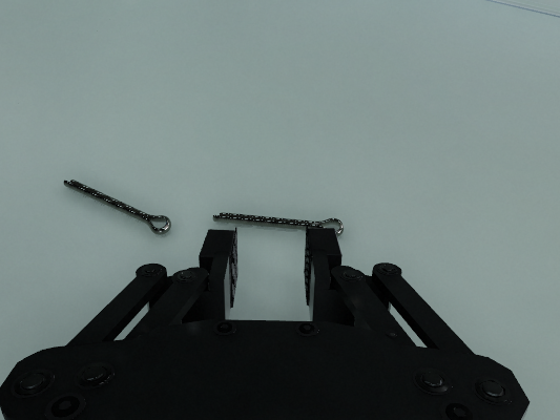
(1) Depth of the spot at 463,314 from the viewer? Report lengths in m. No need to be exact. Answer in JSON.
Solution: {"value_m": 0.18}
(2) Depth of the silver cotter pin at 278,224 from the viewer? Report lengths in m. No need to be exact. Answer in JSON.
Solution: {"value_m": 0.20}
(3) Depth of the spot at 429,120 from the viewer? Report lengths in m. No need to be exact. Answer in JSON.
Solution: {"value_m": 0.23}
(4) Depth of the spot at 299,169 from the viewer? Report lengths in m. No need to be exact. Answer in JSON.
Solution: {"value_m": 0.22}
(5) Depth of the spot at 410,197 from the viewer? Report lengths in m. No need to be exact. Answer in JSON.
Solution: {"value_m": 0.21}
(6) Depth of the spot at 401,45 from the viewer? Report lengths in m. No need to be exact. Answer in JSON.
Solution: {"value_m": 0.27}
